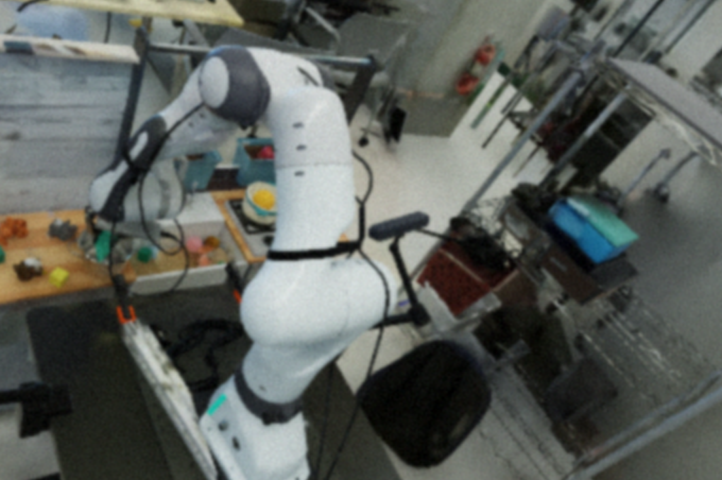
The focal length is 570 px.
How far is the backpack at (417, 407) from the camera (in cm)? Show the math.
Physical size ≈ 44.6 cm
Endpoints: (384, 441), (472, 353)
Size in the image = √((472 − 384)² + (441 − 353)²) = 124 px
Depth = focal length × physical size / size in the image = 570 × 44.6 / 124 = 205.0 cm
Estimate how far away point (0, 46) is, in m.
1.042
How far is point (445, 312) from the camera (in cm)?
230.2
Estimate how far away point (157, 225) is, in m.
1.218
